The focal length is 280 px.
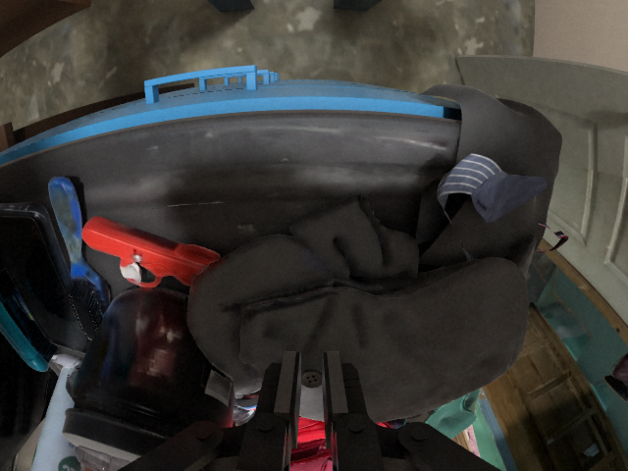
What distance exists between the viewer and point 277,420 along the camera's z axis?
0.237ft

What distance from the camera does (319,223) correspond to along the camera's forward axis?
0.16 m

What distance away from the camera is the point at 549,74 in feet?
1.77

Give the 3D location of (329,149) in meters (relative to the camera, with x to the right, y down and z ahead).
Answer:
(0.008, -0.047, 0.150)

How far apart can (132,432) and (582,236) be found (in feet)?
4.17

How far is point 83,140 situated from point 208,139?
3.50 inches

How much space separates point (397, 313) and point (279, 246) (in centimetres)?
7.8

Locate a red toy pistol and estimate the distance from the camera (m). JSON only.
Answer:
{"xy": [150, 246], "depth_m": 0.151}

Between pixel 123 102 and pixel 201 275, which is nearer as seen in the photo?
pixel 201 275

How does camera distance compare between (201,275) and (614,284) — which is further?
(614,284)

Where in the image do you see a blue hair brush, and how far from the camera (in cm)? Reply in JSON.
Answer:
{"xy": [89, 294], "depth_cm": 16.4}

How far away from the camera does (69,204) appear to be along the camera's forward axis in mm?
128

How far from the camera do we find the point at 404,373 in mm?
148

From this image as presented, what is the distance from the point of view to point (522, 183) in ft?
0.40

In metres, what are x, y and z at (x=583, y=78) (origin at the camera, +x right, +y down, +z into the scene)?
(0.726, -0.425, 0.420)

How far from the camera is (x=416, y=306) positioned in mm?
150

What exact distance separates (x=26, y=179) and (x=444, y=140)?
0.974 feet

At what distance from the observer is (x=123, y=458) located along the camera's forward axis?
0.340ft

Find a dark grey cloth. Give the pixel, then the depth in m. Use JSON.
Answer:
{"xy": [263, 314], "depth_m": 0.143}

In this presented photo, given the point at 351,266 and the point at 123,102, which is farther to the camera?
the point at 123,102
